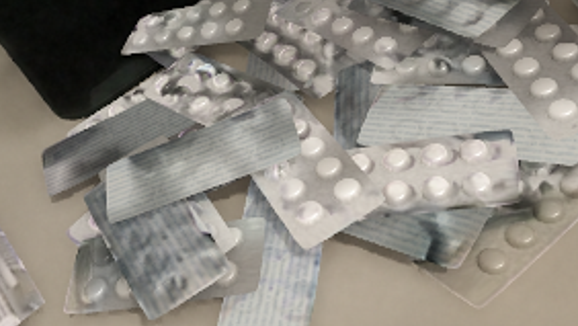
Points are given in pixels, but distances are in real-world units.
What distance is there between the point at 484,257 and the point at 314,288?

Approximately 5.8 cm

Taking depth into account, what's the distance between the point at 480,195 and the point at 197,263?

Approximately 10.1 cm

the depth at the point at 314,288?

Approximately 24.8 cm

Compared with the point at 115,115, is the point at 484,257 farther from the camera?

No

Camera distance of the point at 11,316?

Approximately 27.6 cm

